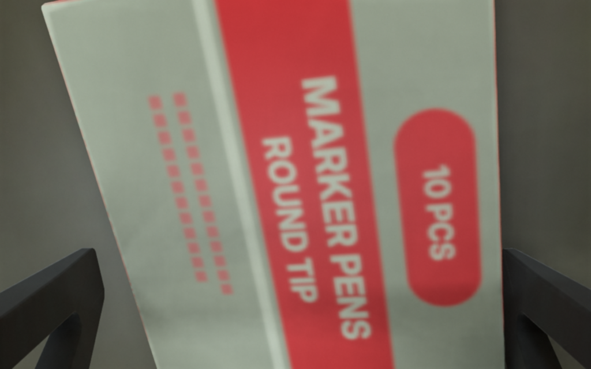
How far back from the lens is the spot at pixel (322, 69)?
0.100 m
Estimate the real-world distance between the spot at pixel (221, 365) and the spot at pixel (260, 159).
0.053 m
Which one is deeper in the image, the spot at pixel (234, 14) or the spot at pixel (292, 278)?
the spot at pixel (292, 278)
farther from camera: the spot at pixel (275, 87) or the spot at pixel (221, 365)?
the spot at pixel (221, 365)
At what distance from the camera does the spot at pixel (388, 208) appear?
0.109 m
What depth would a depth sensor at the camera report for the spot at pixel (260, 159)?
0.109 m
